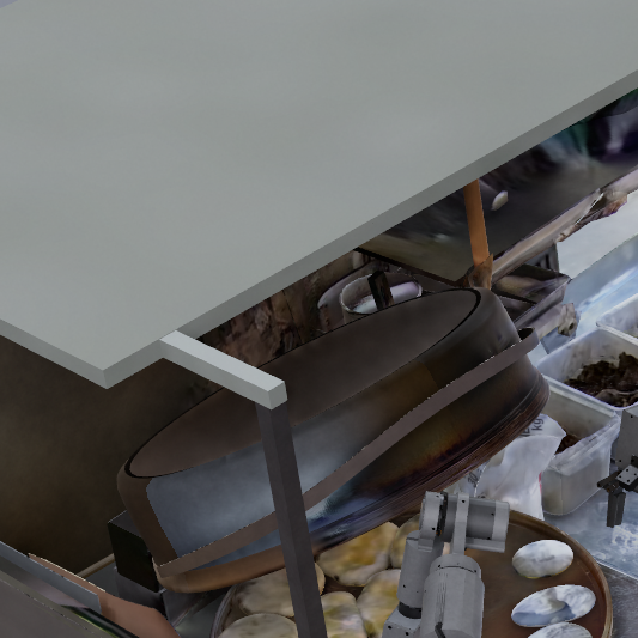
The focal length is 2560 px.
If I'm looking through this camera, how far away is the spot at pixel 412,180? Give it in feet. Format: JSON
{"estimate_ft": 10}
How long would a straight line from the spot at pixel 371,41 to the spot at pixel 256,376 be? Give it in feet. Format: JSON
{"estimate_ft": 3}
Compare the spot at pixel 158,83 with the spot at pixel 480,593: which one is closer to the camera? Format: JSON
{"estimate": "spot at pixel 480,593"}
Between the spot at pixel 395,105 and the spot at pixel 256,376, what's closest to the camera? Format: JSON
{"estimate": "spot at pixel 256,376"}
